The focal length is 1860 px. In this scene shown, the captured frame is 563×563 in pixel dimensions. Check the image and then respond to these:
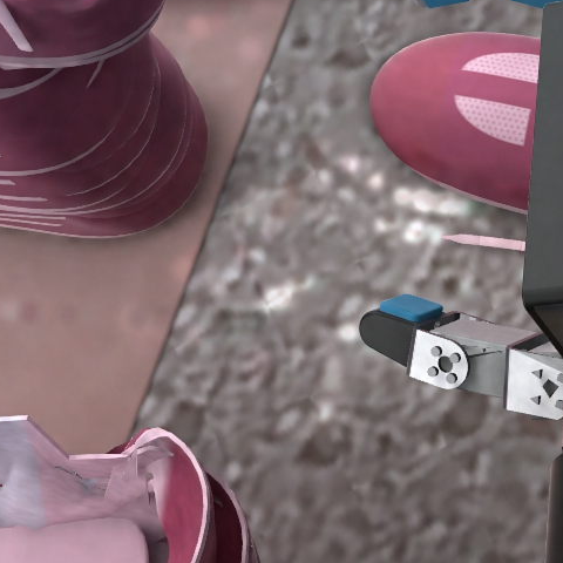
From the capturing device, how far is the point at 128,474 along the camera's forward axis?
85.7 cm

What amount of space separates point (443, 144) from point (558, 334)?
21.60 inches

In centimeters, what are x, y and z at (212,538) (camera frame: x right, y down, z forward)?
(-3.0, 11.3, 82.2)

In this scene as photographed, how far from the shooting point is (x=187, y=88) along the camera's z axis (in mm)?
1077

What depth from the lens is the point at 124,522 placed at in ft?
2.912

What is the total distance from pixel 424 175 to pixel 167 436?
39.1 centimetres

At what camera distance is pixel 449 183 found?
3.731 ft

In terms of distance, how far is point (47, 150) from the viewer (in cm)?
90.2

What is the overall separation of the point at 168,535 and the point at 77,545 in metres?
0.069

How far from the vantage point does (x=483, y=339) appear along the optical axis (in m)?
0.690

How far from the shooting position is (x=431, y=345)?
0.695 meters

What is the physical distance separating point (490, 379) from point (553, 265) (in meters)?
0.140

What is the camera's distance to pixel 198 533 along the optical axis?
817 millimetres

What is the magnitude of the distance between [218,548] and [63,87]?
0.222m

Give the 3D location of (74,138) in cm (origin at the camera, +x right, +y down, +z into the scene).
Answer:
(-10.0, -6.9, 90.5)

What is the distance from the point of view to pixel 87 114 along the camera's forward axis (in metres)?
0.893

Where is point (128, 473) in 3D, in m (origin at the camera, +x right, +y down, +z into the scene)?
(-0.070, 0.087, 0.856)
